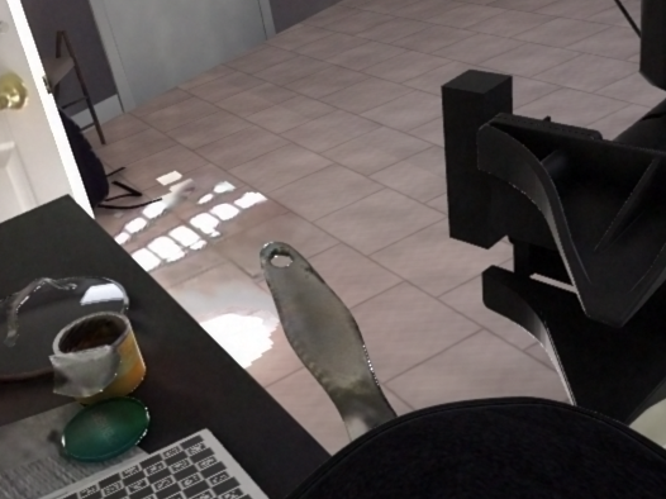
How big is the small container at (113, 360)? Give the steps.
Physical size ≈ 9.1 cm
Edge pixels: (53, 366), (137, 348)
Apparent size = sqrt((137 - 53)^2 + (366 - 348)^2) = 86 px
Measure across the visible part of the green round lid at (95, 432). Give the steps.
Physical size ≈ 8.7 cm
Edge pixels: (62, 444), (147, 415)
Apparent size = sqrt((147 - 62)^2 + (444 - 415)^2) = 90 px
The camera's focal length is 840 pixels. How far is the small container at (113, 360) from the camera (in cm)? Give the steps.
Distance = focal length * physical size / apparent size = 840 * 9.1 / 86 = 88.9 cm
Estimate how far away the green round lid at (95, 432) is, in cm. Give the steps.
Distance = focal length * physical size / apparent size = 840 * 8.7 / 90 = 81.2 cm
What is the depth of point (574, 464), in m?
0.253
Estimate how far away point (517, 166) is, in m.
0.351
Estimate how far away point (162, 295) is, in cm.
102.2
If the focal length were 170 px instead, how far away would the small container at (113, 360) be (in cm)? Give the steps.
Distance = focal length * physical size / apparent size = 170 * 9.1 / 86 = 18.0 cm
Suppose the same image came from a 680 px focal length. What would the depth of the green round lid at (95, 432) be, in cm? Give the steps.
Distance = focal length * physical size / apparent size = 680 * 8.7 / 90 = 65.7 cm
